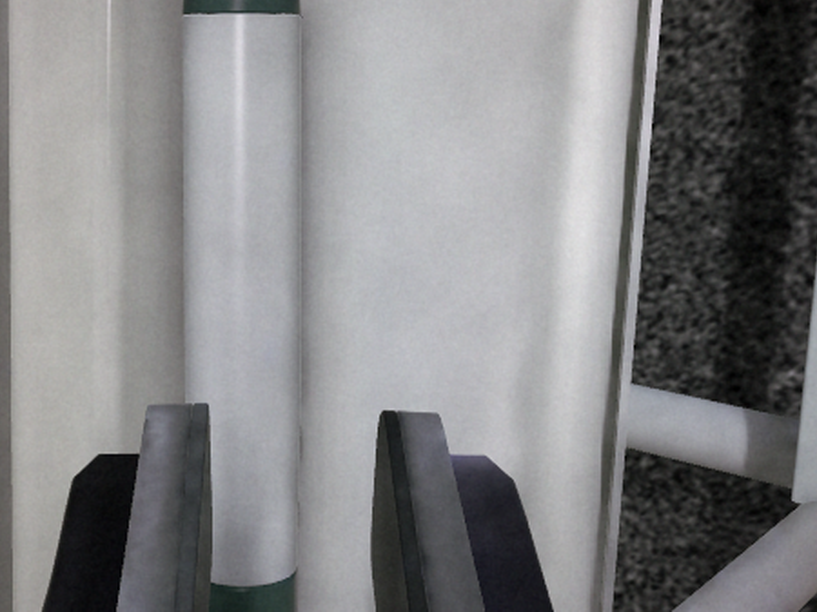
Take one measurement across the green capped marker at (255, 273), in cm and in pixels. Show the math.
Physical span ≈ 1.8 cm
Opposite edges: (183, 273), (300, 273)
Span in the image = 300 − 183 = 117 px
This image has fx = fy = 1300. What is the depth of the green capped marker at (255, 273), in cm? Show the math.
Distance from the camera = focal length × physical span / span in the image = 1300 × 1.8 / 117 = 20.0 cm
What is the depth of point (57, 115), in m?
0.199
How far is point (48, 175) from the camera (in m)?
0.202
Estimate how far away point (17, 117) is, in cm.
20.5
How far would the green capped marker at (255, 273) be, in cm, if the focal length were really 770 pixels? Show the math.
Distance from the camera = focal length × physical span / span in the image = 770 × 1.8 / 117 = 11.8 cm
